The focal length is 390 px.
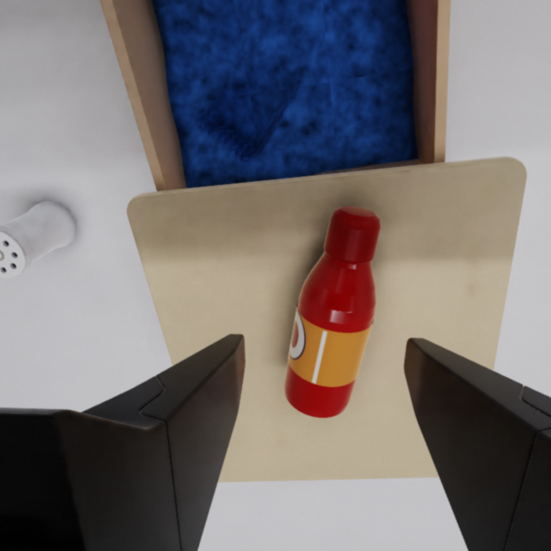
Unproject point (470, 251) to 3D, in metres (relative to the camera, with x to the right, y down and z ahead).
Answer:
(0.075, -0.008, 0.147)

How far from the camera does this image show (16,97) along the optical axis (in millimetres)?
236

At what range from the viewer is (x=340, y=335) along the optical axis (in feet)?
0.433

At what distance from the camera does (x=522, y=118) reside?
8.61 inches

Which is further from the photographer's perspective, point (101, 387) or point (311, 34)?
point (101, 387)

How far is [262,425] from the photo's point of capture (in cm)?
19.3

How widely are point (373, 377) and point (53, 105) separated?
0.771 ft

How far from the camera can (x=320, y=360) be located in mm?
138

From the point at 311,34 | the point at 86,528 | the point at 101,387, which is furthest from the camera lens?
the point at 101,387

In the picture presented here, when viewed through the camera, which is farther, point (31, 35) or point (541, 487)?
point (31, 35)

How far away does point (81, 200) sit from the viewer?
0.259 m

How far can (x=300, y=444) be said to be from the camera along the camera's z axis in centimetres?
19.7

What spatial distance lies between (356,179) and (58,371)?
301 millimetres

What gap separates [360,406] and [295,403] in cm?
4.8

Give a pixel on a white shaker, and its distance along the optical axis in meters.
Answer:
(24, 239), 0.220 meters

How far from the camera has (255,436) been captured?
197 mm

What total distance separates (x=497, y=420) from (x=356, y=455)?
0.151 m

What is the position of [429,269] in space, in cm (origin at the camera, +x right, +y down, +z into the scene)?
(6.1, -0.1, 15.1)
